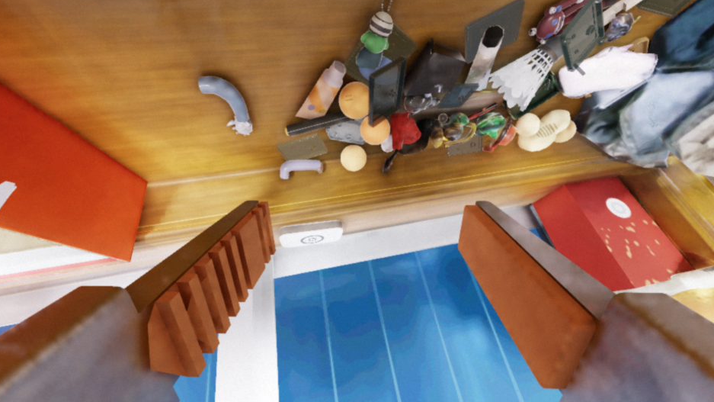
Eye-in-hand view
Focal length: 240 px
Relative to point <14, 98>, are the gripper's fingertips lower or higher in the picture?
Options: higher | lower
lower
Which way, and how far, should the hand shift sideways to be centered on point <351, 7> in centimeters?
Left 1.5 cm.
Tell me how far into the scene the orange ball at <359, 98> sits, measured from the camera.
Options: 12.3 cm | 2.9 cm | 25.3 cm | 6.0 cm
25.3 cm
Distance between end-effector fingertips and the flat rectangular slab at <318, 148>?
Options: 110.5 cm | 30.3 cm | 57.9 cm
30.3 cm
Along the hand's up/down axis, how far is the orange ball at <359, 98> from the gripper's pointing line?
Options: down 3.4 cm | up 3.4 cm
up 3.4 cm
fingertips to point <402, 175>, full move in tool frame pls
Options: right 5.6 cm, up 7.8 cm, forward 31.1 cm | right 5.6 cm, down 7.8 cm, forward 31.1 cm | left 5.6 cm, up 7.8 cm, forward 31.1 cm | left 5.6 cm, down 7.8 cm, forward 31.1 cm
right 5.6 cm, down 7.8 cm, forward 31.1 cm
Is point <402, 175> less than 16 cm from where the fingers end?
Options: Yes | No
No
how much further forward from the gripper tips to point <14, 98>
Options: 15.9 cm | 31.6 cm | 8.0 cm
15.9 cm
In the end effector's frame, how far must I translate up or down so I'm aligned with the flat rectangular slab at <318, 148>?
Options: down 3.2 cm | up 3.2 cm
down 3.2 cm
